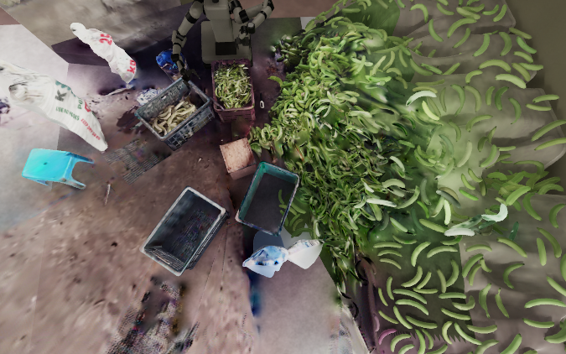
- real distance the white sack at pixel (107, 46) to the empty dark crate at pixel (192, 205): 1.5 m
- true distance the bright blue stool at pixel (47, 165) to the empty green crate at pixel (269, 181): 1.8 m
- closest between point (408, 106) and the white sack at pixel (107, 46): Point (408, 106)
